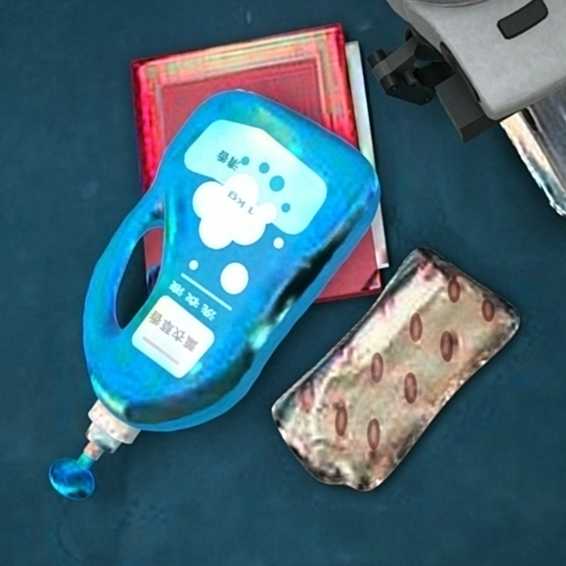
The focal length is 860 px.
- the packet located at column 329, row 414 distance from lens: 562mm
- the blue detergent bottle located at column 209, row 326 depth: 525mm
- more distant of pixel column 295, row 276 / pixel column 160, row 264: pixel column 160, row 264
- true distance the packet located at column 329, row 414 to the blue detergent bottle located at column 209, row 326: 104mm
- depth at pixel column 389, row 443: 551mm
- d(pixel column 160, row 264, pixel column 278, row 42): 183mm
